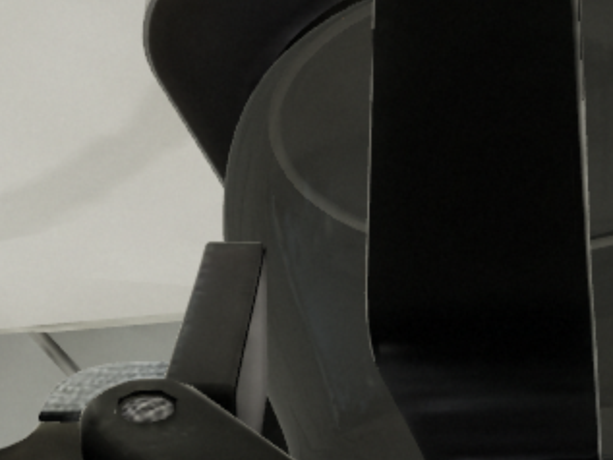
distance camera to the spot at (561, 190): 14.1 centimeters
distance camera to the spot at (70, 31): 32.4 centimeters
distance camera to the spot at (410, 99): 15.1 centimeters
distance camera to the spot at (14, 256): 43.5 centimeters
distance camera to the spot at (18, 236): 42.2 centimeters
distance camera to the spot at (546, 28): 15.2 centimeters
